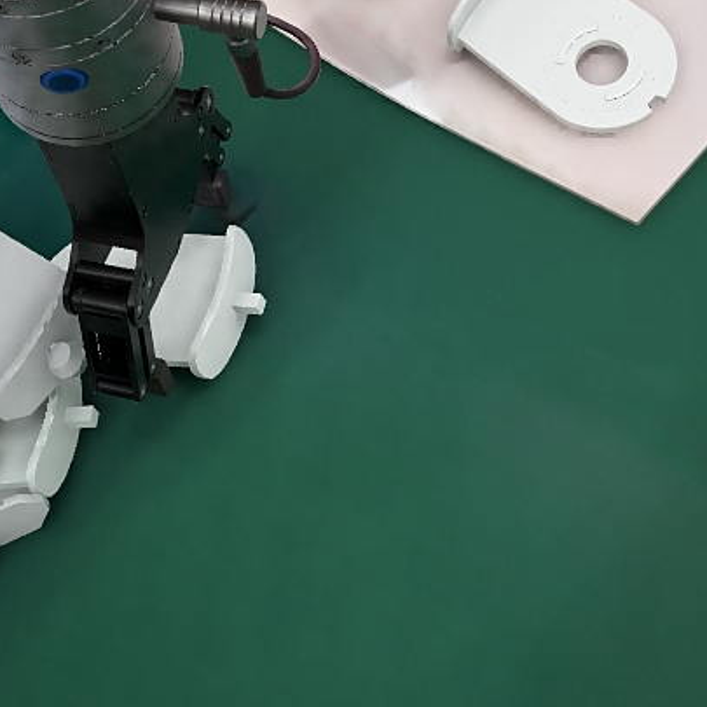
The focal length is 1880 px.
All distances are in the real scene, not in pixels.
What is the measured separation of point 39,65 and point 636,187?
0.841 ft

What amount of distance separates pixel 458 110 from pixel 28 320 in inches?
7.10

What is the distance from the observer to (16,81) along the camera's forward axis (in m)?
0.52

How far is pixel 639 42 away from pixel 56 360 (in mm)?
246

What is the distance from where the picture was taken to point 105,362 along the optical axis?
642 mm

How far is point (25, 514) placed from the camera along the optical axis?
673mm

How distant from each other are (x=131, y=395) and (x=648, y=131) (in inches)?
8.42

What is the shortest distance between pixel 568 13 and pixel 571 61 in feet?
0.07

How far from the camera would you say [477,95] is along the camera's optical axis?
71.8cm

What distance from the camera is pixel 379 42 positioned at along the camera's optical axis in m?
0.74

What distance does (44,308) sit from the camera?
2.209 feet

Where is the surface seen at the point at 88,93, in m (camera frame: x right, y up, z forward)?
(-0.073, 0.072, 0.522)

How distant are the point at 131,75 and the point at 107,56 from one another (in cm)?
1.5

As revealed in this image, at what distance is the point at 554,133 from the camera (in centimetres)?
70.1

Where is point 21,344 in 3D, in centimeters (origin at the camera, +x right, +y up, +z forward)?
(-11.8, 0.3, 67.2)

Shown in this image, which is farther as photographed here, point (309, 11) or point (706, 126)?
point (309, 11)

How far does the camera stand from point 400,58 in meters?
0.73

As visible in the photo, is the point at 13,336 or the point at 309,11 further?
the point at 309,11

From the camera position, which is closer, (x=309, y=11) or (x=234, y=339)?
(x=234, y=339)

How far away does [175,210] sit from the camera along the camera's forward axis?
0.63 metres

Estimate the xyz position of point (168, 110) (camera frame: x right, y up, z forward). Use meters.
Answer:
(-0.059, 0.078, 0.602)
